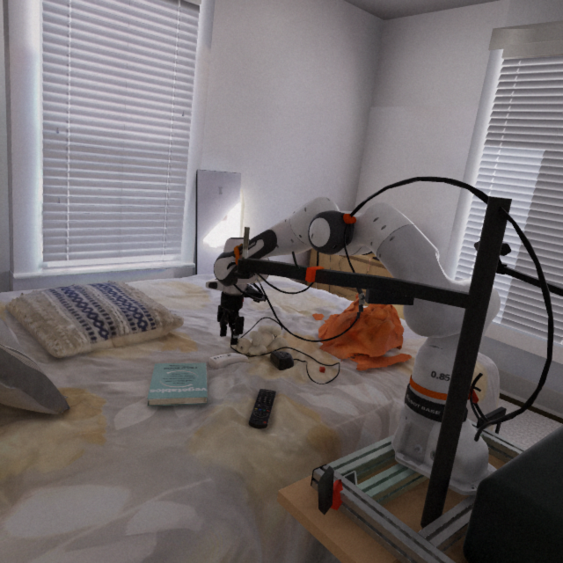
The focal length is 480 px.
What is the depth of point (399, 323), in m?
1.86
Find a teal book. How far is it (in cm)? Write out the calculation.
Location: (186, 383)
Opposite edges: (150, 384), (206, 383)
Size in pixels = √((206 - 150)² + (384 - 383)²) = 56 px
Physical size ≈ 15.9 cm
Distance = focal length · physical size / size in pixels = 480 · 15.9 / 56 = 136.3 cm
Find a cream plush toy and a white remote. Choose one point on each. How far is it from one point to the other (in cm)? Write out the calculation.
Cream plush toy: at (262, 342), depth ≈ 174.9 cm
White remote: at (235, 357), depth ≈ 162.0 cm
Offset in the image plane ≈ 9.4 cm
Depth offset = 174.9 - 162.0 = 12.9 cm
Straight-line distance = √(offset in the image plane² + depth offset²) = √(9.4² + 12.9²) = 16.0 cm
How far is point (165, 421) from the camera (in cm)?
122.6
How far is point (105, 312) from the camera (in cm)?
167.8
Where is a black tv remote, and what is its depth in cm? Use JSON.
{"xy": [262, 412], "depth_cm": 127.5}
